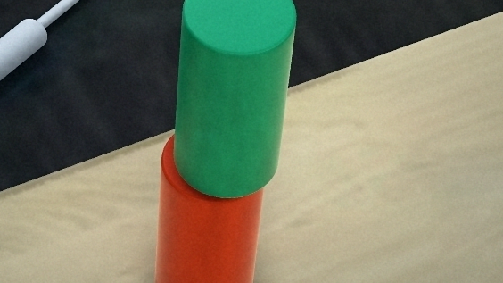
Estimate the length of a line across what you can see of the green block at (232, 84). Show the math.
Actual size ~ 2.9 cm
Edges: (178, 81), (287, 88)
Size in pixels = sqrt((287 - 178)**2 + (88 - 81)**2) = 109 px
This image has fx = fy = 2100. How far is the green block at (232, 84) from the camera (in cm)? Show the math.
Distance = focal length * actual size / size in pixels = 2100 * 2.9 / 109 = 55.9 cm
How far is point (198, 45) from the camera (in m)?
0.534
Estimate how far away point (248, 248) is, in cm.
60.2
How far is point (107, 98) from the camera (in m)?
1.813
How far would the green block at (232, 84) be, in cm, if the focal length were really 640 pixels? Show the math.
Distance = focal length * actual size / size in pixels = 640 * 2.9 / 109 = 17.0 cm
